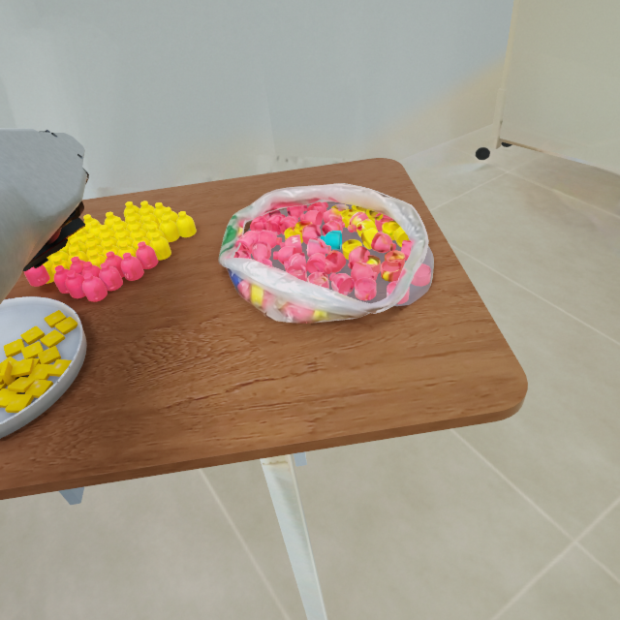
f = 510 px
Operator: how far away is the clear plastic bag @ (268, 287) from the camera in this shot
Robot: 663 mm
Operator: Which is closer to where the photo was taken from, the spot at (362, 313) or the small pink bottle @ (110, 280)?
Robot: the spot at (362, 313)
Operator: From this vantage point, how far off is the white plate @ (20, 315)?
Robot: 701 mm
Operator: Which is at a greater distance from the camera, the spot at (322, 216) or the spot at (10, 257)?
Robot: the spot at (322, 216)
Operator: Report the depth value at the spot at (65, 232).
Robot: 665 mm
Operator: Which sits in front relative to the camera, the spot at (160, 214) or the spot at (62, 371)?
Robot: the spot at (62, 371)
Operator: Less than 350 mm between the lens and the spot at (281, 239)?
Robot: no
